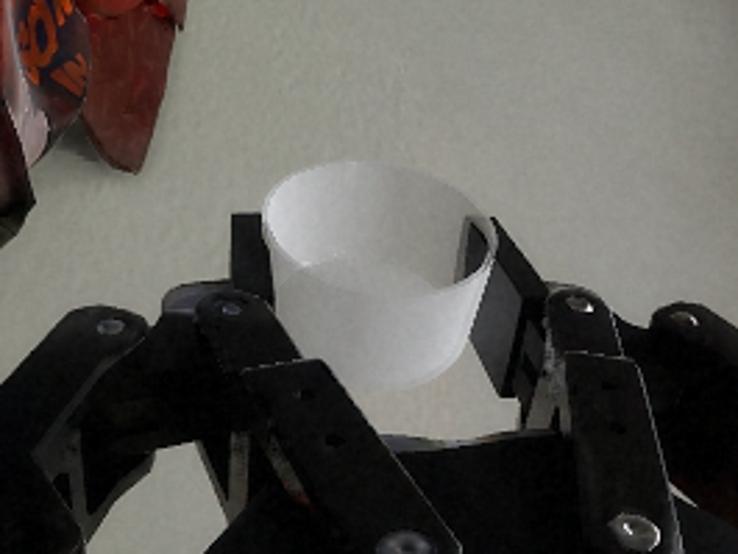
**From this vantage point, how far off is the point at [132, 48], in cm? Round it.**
That's 62 cm.

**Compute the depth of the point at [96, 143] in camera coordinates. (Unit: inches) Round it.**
I'd say 23 in.

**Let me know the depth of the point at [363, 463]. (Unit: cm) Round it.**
The point at [363, 463] sits about 9 cm away.

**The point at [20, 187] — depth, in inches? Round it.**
14 in, roughly.

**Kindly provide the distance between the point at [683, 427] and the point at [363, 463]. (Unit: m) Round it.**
Close to 0.08 m.

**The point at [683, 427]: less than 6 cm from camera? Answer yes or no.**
No.

